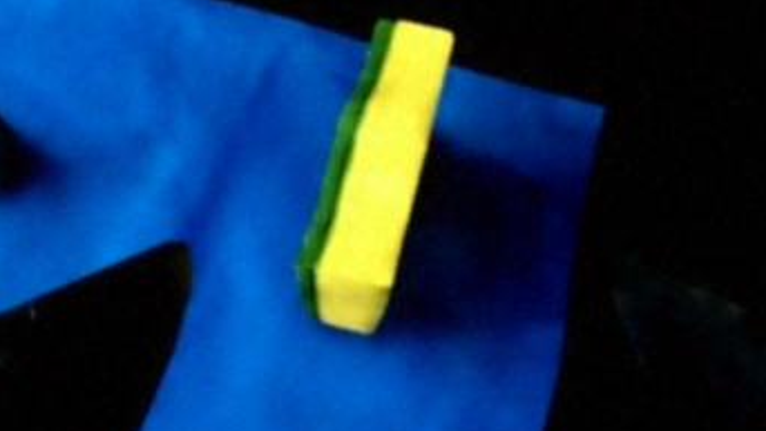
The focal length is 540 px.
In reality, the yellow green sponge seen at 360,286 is 1 inch wide.
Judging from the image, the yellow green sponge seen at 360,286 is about 5 inches long.
